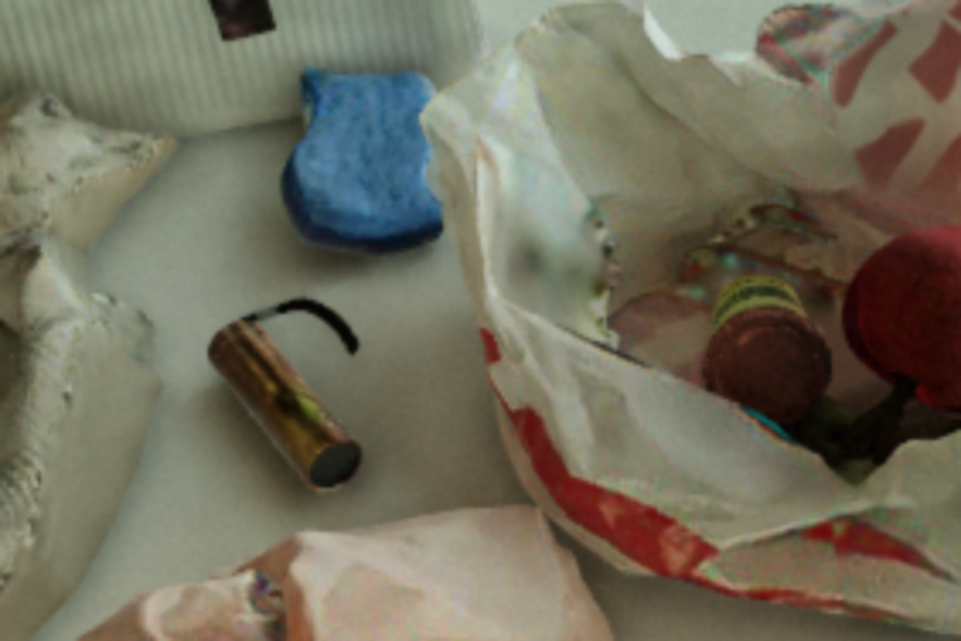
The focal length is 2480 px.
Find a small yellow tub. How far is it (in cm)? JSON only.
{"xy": [751, 363], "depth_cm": 98.6}
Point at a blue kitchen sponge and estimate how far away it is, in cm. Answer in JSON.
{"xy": [332, 199], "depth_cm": 109.5}
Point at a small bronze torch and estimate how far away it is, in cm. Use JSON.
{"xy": [240, 339], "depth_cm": 102.5}
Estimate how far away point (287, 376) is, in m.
1.01
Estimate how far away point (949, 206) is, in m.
1.08
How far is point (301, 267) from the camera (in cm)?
109.7
